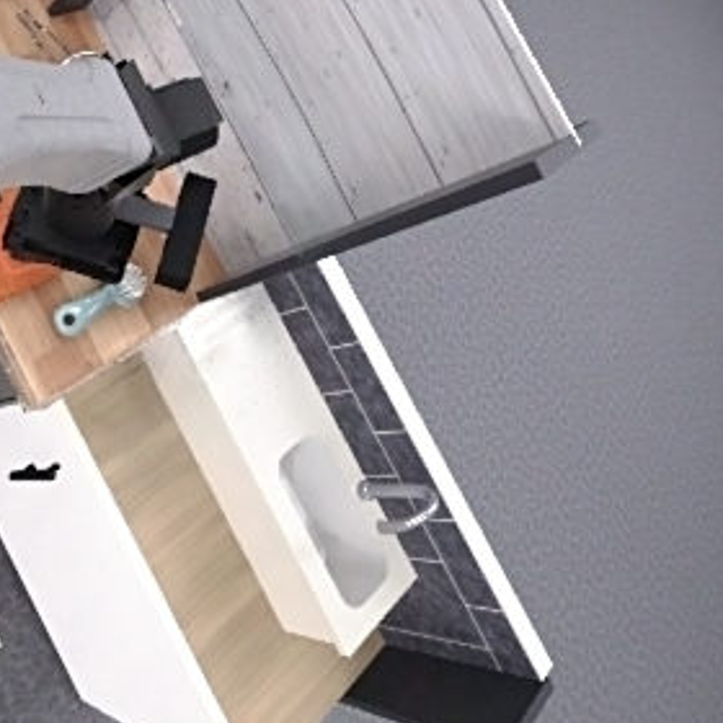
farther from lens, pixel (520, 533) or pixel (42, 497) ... pixel (520, 533)
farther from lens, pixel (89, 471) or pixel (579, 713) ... pixel (579, 713)
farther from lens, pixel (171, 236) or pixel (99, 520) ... pixel (99, 520)
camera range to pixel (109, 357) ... 28 in
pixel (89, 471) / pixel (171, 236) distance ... 14 in
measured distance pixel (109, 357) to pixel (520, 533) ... 57 in
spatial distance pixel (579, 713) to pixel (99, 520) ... 58 in
